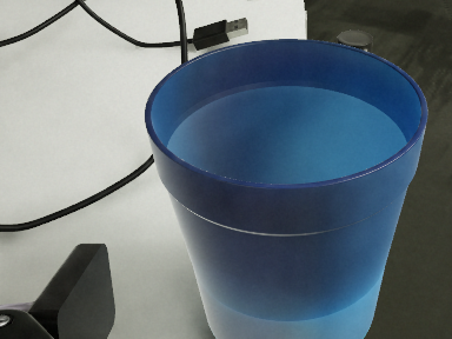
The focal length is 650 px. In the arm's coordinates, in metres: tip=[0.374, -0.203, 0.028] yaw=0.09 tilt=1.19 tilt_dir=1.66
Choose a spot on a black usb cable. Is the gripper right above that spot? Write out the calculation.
Black usb cable: at (201, 41)
Spot straight below the gripper: below the image
Error right in the image ≈ -0.053 m
Error up in the image ≈ 0.216 m
Image right, in the arm's axes = (cos(yaw), sin(yaw)) = (cos(0.09), sin(0.09)) = (0.996, 0.090)
Image up, in the arm's axes = (-sin(yaw), cos(yaw)) = (-0.090, 0.996)
Move = error right × image right + error up × image up = -0.053 × (0.996, 0.090) + 0.216 × (-0.090, 0.996) = (-0.072, 0.210) m
Target = tip + move = (0.374, -0.203) + (-0.072, 0.210) = (0.302, 0.007) m
Length of the move = √((-0.072)² + 0.210²) = 0.222 m
Lined up (within 0.02 m)? 0.222 ≥ 0.02, so no
